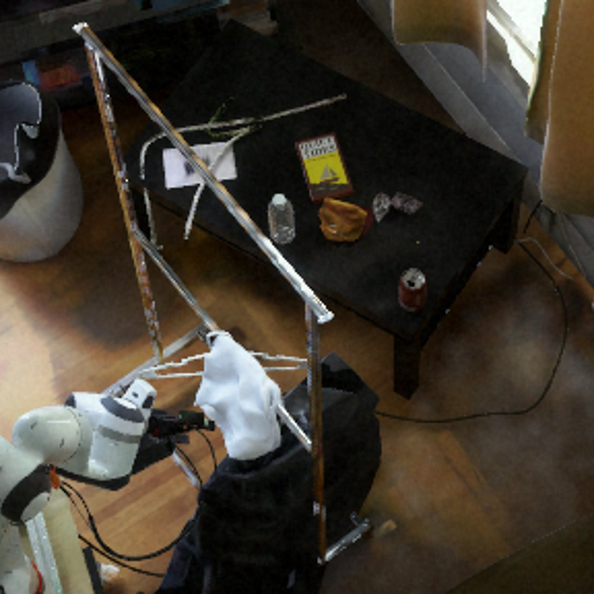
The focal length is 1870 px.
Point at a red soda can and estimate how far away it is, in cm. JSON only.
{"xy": [409, 300], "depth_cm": 454.1}
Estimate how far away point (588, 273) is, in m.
5.025
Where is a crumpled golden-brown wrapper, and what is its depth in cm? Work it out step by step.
Pixel: (351, 221)
Endpoints: (319, 216), (362, 227)
Span in pixels = sqrt((362 - 319)^2 + (227 - 216)^2) = 44 px
Real span: about 11.1 cm
Distance from the camera = focal length * real span / span in pixels = 1870 * 11.1 / 44 = 471.8 cm
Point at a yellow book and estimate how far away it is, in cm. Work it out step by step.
Pixel: (322, 184)
Endpoints: (303, 174), (344, 162)
Span in pixels = sqrt((344 - 303)^2 + (174 - 162)^2) = 43 px
Real span: about 11.0 cm
Distance from the camera = focal length * real span / span in pixels = 1870 * 11.0 / 43 = 478.4 cm
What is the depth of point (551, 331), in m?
5.013
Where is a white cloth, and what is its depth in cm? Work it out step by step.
Pixel: (232, 388)
Endpoints: (208, 355), (272, 449)
Span in pixels = sqrt((272 - 208)^2 + (449 - 355)^2) = 114 px
Real span: about 25.4 cm
Distance from the camera = focal length * real span / span in pixels = 1870 * 25.4 / 114 = 416.6 cm
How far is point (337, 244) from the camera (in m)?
4.696
